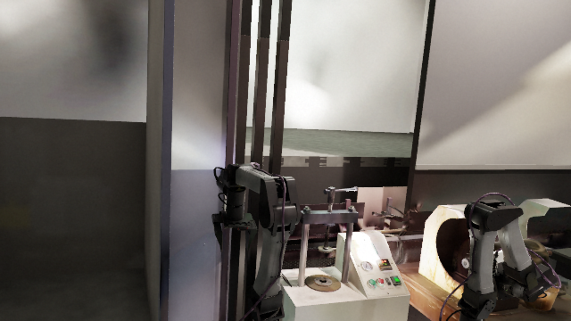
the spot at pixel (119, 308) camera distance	2.72 m
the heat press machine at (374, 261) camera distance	1.56 m
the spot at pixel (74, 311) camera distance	2.64 m
